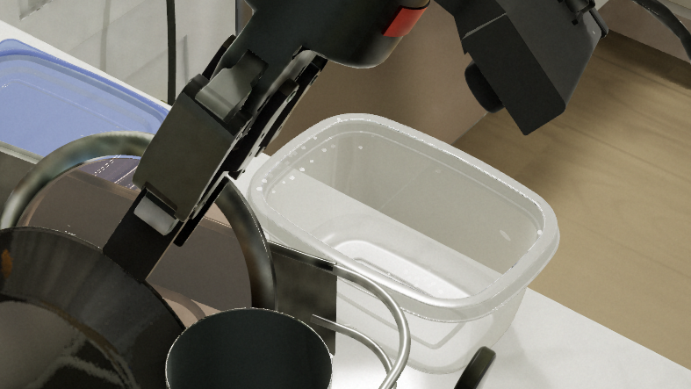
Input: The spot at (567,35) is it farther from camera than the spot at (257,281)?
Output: No
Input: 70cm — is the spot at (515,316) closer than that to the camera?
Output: No
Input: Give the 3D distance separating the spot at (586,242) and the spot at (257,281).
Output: 166.5cm
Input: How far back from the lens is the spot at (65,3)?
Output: 150.2cm
